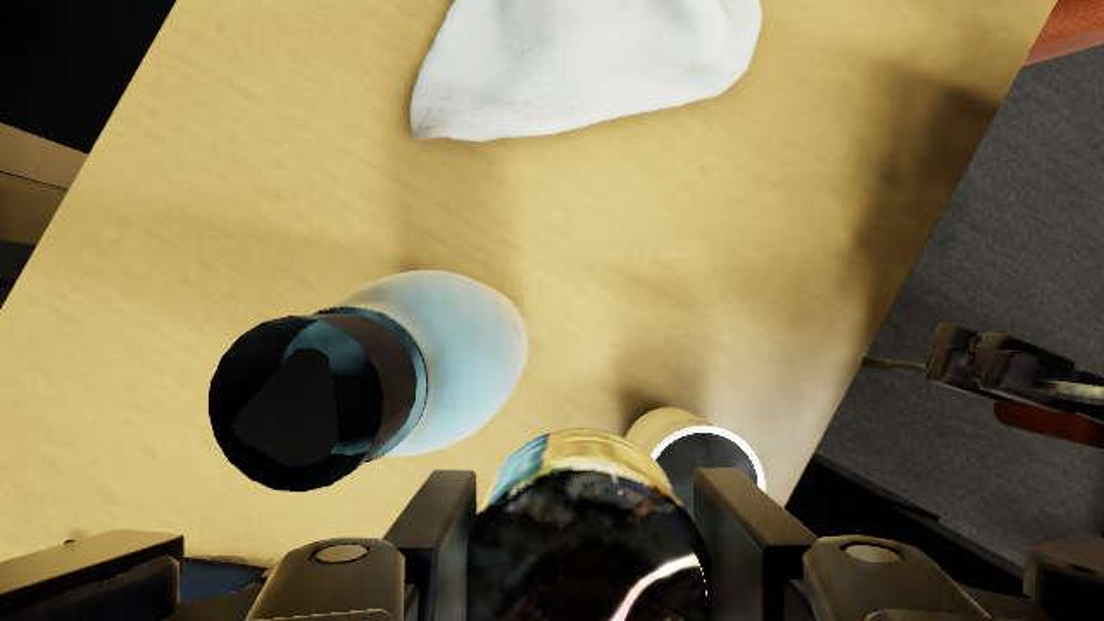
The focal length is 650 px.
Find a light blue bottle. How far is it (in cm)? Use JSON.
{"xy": [392, 349], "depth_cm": 13.7}
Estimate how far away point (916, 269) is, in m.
1.15
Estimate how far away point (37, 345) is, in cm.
37.7
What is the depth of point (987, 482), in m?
1.15
